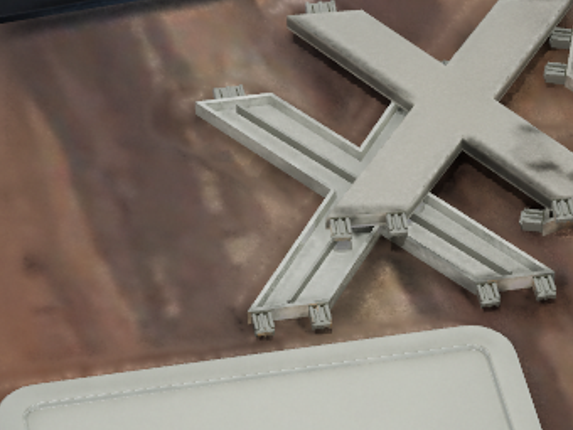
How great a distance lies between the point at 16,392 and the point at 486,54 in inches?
12.65

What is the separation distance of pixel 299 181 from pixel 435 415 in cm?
17.7

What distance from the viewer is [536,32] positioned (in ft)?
5.580

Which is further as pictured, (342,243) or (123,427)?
(342,243)

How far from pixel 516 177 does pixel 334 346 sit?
0.144 metres

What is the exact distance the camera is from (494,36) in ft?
5.574

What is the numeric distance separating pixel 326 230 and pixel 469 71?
12.4 centimetres

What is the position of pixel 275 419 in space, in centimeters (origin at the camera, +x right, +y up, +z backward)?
(-0.5, -9.3, -151.8)

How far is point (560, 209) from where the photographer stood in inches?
63.47

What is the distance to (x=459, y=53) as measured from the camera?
1.689 meters

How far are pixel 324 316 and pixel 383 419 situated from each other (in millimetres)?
75

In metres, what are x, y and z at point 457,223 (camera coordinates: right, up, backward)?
(0.083, -0.004, -1.622)

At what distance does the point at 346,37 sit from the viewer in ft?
5.568

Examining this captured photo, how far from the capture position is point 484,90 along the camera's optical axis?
166.9cm

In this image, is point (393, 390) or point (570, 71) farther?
point (570, 71)

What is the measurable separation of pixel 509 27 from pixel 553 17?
0.024 m

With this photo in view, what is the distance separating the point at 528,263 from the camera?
1.599m

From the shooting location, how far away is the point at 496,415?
1521mm

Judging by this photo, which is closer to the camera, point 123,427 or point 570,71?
point 123,427

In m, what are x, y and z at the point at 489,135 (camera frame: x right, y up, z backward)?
(0.100, 0.039, -1.645)

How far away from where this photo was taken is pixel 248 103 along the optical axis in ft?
5.512
